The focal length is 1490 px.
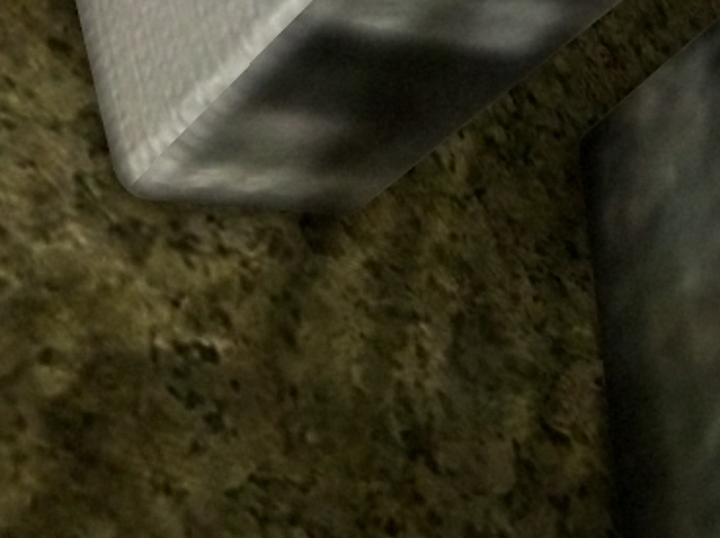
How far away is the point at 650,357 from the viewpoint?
411 millimetres

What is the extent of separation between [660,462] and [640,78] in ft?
0.549

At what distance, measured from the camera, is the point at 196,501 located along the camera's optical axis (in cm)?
32.5

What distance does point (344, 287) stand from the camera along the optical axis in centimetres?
38.2

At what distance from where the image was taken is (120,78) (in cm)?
35.3

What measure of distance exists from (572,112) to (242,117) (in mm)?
178

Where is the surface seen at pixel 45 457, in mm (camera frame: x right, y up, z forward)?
(-65, -39, 308)

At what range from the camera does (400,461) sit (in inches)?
14.43

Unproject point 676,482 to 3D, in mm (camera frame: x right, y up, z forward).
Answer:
(82, -55, 388)

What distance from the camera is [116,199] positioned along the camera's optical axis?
1.150ft

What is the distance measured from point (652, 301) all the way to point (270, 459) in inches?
5.16

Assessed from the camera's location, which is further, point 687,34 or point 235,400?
point 687,34

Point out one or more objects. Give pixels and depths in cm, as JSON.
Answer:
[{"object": "rectangular container", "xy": [254, 51], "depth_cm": 31.3}]

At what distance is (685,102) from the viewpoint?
1.414 feet

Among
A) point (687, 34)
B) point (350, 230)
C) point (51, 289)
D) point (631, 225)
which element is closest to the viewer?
point (51, 289)

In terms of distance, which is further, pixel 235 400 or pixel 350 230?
pixel 350 230

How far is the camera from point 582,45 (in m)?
0.502
